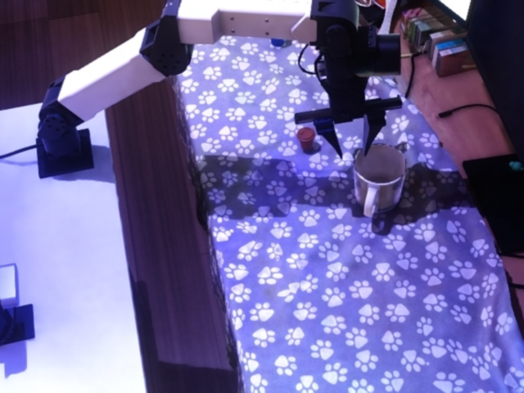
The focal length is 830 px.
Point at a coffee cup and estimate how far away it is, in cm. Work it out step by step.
Location: (385, 173)
Opposite edges: (380, 143), (380, 212)
Size in pixels = 212 - 143 = 69 px
Real size ≈ 11.6 cm
Depth = focal length * real size / size in pixels = 830 * 11.6 / 69 = 139.5 cm
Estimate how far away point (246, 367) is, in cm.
124.2
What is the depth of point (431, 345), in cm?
126.0
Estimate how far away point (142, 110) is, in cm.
256.6
